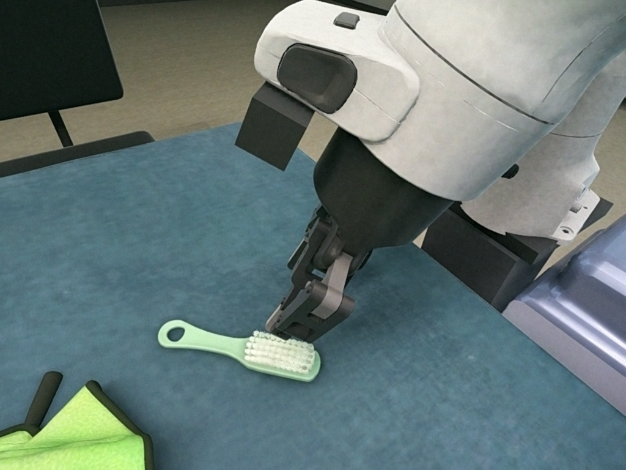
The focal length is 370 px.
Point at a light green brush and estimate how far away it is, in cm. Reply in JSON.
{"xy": [280, 358], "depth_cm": 34.1}
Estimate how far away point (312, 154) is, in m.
2.13
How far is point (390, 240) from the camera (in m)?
0.20
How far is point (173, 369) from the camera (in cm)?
34.7
